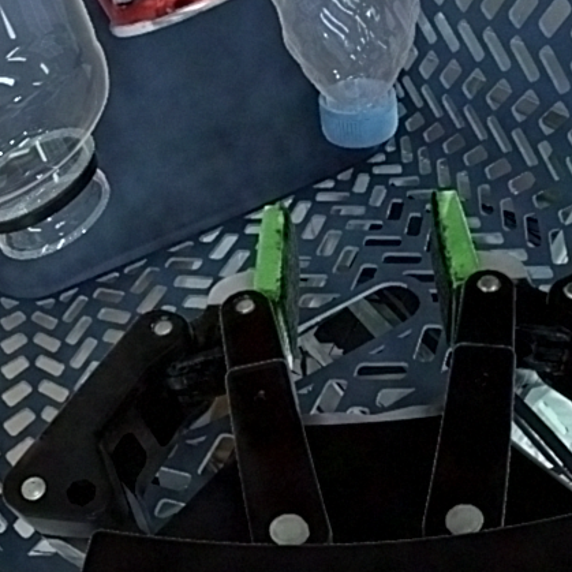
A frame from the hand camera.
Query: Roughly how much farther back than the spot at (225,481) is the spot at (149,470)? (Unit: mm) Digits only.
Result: 25
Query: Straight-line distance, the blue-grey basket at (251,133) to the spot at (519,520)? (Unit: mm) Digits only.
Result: 183
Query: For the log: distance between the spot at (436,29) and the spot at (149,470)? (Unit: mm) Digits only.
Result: 177
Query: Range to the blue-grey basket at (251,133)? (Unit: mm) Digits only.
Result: 223
